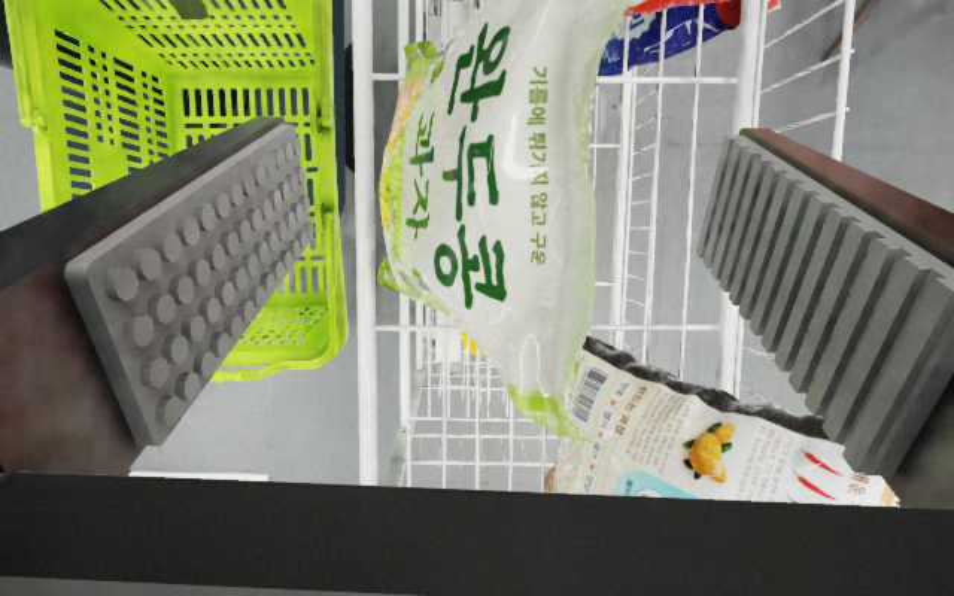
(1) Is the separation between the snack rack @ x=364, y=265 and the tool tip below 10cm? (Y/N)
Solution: N
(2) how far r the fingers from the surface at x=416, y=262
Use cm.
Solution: 12.2cm
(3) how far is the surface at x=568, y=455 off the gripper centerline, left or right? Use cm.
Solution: Right: 4.6cm
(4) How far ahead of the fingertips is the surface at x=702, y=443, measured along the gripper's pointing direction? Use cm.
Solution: 9.5cm
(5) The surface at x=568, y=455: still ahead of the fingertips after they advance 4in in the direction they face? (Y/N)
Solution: Y
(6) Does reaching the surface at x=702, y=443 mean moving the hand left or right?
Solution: Right
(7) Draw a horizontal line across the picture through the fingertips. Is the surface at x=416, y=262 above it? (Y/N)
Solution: N
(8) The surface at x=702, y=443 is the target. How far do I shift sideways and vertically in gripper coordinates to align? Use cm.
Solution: Right: 10.3cm, down: 16.5cm
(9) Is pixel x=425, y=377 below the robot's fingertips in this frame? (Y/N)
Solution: Y
